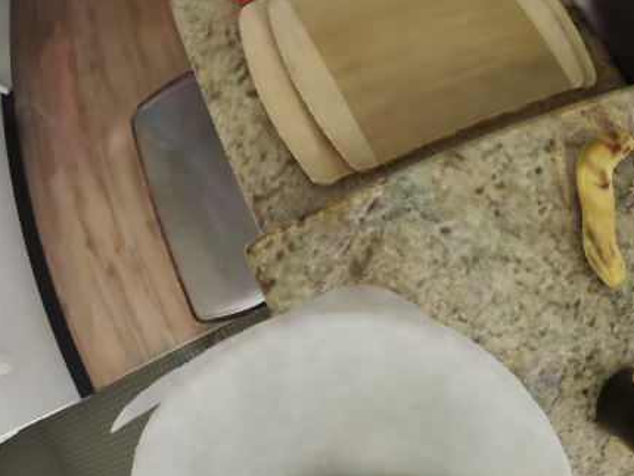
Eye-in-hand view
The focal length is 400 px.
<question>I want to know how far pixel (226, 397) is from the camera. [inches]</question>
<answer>around 3.6 in</answer>
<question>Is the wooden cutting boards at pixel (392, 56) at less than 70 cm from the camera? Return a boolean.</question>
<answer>true</answer>
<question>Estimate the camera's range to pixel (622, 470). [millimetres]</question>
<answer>around 303 mm</answer>
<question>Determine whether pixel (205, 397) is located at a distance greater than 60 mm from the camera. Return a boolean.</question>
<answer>true</answer>
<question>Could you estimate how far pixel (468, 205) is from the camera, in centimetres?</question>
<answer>around 35.7 cm</answer>
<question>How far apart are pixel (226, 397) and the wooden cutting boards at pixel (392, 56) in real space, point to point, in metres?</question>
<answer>around 0.468 m</answer>
